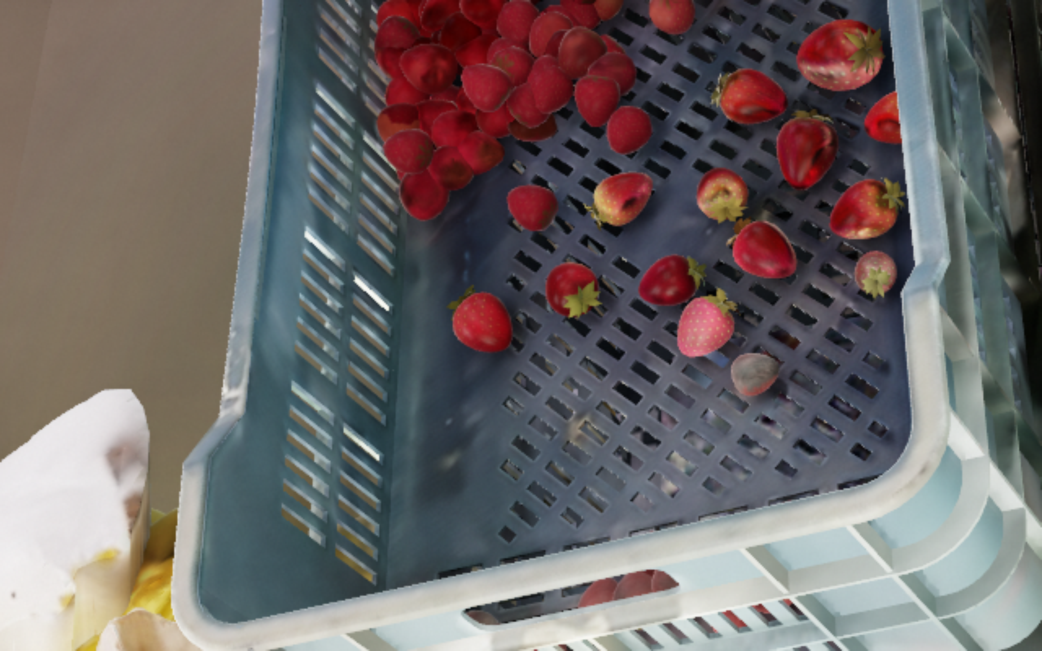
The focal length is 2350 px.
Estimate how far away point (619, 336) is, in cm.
130.0
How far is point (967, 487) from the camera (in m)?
1.01
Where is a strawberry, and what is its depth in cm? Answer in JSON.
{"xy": [634, 192], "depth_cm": 131.5}
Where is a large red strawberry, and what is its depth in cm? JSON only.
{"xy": [852, 61], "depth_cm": 127.3}
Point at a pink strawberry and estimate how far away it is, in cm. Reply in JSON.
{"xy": [707, 326], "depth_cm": 123.9}
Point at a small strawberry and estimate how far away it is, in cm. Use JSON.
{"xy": [873, 266], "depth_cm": 121.0}
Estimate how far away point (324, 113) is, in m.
1.36
